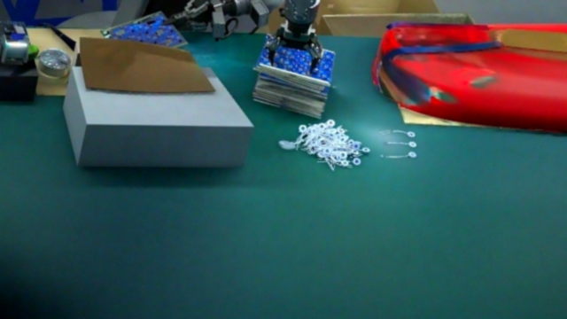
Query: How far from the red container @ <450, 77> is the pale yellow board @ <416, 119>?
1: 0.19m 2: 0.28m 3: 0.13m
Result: 3
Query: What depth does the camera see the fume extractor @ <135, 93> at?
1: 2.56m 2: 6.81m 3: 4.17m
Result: 3
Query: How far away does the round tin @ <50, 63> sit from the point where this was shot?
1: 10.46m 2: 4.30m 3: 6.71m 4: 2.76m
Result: 2
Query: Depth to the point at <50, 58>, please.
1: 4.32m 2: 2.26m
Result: 1
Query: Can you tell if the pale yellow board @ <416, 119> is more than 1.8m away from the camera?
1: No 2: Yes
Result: 2
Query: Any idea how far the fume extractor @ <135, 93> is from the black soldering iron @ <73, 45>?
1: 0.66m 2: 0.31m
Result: 2
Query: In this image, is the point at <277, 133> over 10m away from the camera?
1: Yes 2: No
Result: 2
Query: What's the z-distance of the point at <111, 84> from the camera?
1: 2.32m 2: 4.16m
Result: 2
